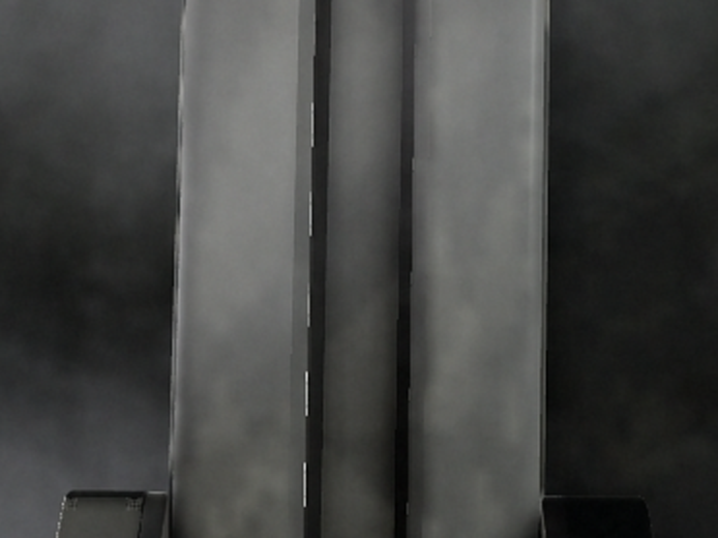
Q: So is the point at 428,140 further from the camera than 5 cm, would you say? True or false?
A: true
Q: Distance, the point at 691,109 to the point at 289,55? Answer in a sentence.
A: It comes to 3.7 cm.
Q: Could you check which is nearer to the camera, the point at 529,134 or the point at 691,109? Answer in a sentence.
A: The nearer one is the point at 529,134.
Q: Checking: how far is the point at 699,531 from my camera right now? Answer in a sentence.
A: Its depth is about 11.4 cm.
